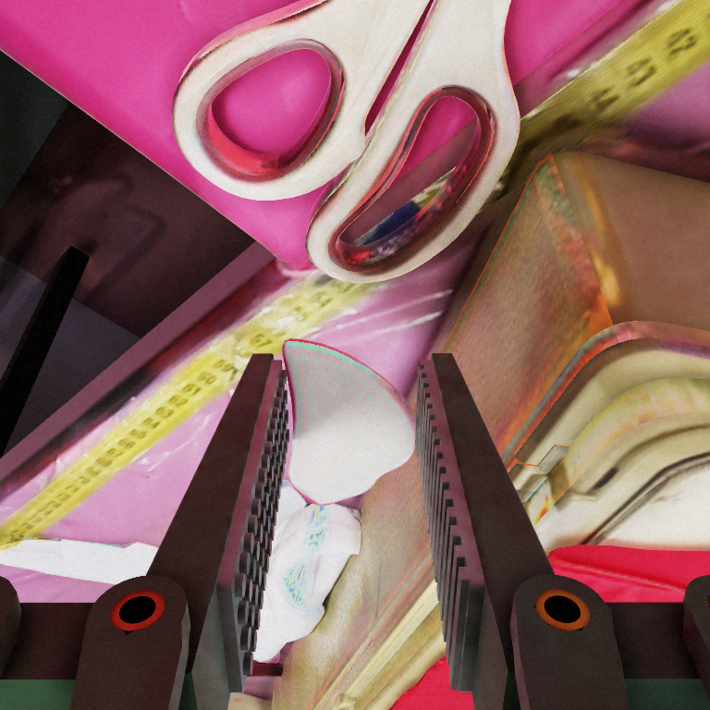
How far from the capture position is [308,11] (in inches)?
5.55

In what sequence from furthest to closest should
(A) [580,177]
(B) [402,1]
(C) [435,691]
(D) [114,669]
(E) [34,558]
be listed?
1. (E) [34,558]
2. (C) [435,691]
3. (A) [580,177]
4. (B) [402,1]
5. (D) [114,669]

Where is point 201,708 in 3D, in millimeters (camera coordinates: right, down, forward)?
(-18, 42, 78)

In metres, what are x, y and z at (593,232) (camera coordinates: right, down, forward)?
(0.055, -0.028, 0.151)

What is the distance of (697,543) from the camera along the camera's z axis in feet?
0.520

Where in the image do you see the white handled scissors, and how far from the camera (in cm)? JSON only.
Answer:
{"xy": [439, 67], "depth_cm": 14.8}

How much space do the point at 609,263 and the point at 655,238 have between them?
0.020 meters

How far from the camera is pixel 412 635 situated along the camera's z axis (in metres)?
0.232

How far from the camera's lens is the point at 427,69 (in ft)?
0.487

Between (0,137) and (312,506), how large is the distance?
583 mm

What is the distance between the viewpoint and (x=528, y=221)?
17.7cm

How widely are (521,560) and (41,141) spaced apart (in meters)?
0.883

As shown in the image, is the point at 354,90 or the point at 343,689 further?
the point at 343,689

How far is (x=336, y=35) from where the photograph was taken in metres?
0.143

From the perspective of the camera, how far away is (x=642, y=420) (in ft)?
0.419

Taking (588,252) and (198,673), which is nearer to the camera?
(198,673)

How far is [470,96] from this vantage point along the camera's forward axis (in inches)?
6.04

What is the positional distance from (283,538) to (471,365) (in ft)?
0.493
